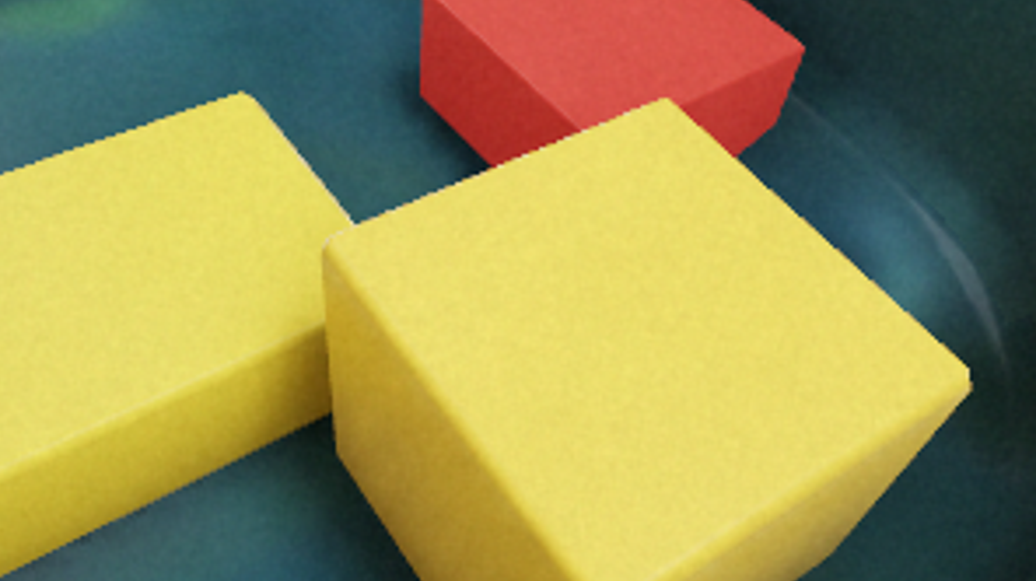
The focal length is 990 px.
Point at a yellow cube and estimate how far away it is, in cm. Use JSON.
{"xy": [628, 467], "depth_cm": 5.3}
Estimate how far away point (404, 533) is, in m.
0.073
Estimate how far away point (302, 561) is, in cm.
7.6
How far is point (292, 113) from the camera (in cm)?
10.6
